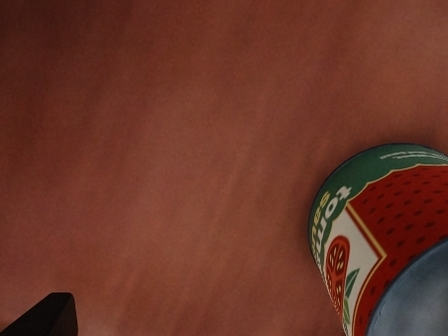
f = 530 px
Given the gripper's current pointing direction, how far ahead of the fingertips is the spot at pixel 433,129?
105 mm
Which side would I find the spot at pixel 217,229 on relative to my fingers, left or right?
left
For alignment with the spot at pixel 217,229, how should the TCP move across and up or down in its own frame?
left by 11 mm, down by 40 mm
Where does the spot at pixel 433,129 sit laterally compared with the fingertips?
right by 70 mm
